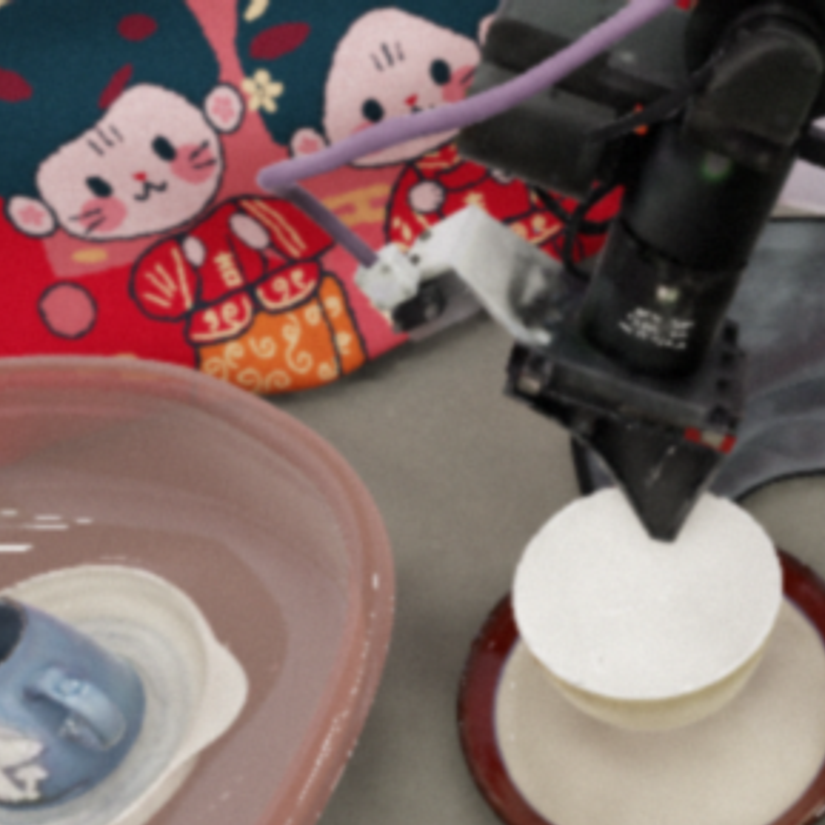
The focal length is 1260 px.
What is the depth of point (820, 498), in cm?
71.0
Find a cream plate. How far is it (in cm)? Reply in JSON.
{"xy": [192, 703], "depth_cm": 67.1}
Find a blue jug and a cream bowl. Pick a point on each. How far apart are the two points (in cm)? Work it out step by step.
Blue jug: at (21, 743), depth: about 61.3 cm
Cream bowl: at (683, 646), depth: about 59.8 cm
Gap in the image plane: about 32.5 cm
Depth gap = 61.3 - 59.8 = 1.5 cm
Total distance = sqrt(gap in the image plane^2 + depth gap^2) = sqrt(32.5^2 + 1.5^2) = 32.5 cm
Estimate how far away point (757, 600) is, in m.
0.58
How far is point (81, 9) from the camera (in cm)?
70.3
